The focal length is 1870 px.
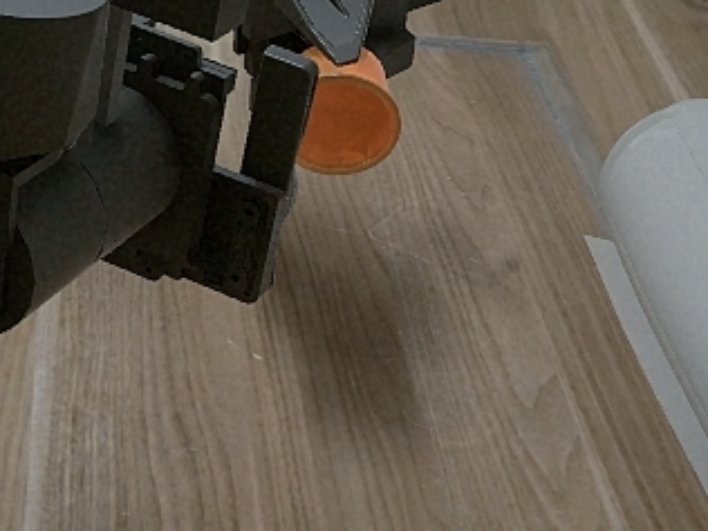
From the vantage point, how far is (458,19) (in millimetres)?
1437

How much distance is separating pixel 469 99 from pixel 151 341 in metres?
0.41

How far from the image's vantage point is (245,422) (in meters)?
0.94

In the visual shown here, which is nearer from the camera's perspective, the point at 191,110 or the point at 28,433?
the point at 191,110

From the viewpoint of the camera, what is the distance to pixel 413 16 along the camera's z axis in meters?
1.43

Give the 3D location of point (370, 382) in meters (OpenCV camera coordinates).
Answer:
(0.009, 0.061, 0.983)

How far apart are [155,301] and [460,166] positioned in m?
0.28

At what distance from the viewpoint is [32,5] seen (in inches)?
22.73

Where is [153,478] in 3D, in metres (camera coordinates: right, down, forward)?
(-0.095, 0.101, 0.885)

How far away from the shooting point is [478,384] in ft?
3.27

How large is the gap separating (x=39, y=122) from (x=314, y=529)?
1.102 ft

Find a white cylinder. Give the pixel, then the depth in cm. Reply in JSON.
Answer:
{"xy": [688, 196], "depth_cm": 102.7}

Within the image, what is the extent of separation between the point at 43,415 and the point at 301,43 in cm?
25.3

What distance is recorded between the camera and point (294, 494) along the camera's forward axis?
89.0 centimetres

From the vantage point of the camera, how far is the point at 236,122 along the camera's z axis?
122.7 centimetres

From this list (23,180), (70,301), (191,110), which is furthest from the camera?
(70,301)

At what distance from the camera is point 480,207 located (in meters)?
1.17

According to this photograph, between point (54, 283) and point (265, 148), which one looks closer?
point (54, 283)
